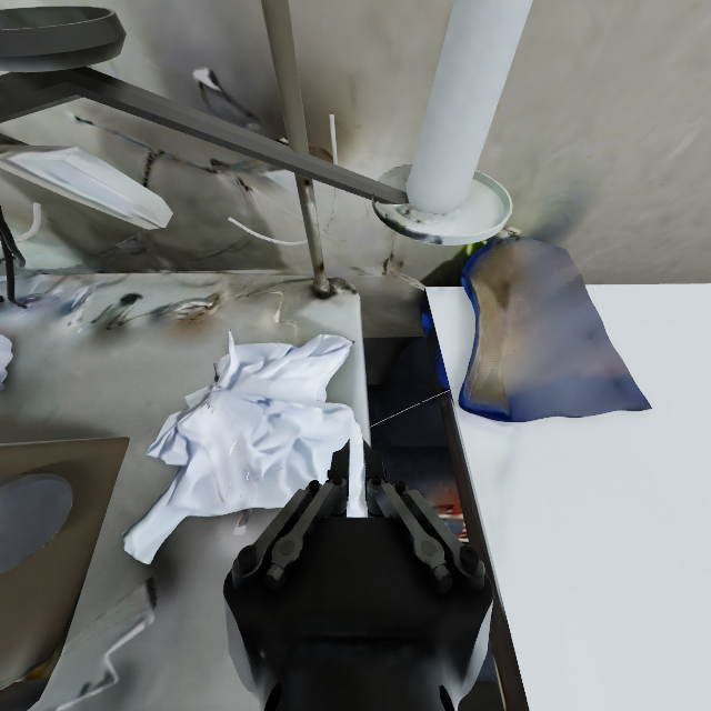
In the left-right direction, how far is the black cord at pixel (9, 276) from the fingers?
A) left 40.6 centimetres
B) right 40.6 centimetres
A
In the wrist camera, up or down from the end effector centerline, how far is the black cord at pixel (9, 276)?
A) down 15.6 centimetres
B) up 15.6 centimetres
B
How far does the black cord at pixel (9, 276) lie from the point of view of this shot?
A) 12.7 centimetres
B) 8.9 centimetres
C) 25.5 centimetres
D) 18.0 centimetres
C
